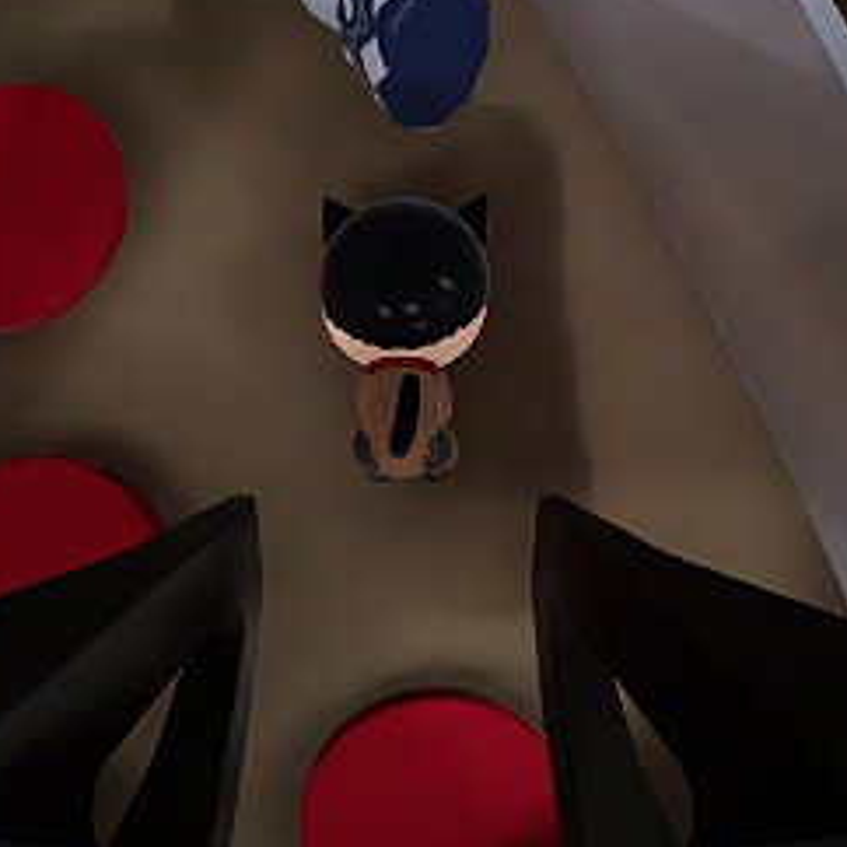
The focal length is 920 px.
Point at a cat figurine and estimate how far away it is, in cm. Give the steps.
Position in the image: (393, 309)
Opposite edges: (404, 199), (404, 476)
Size in the image = 476 - 199 = 277 px
True size: about 4.1 cm
Distance = focal length * true size / size in the image = 920 * 4.1 / 277 = 13.6 cm
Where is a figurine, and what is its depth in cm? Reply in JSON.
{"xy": [383, 12], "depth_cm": 12.8}
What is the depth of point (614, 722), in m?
0.10
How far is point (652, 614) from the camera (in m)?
0.07
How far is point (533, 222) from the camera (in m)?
0.15
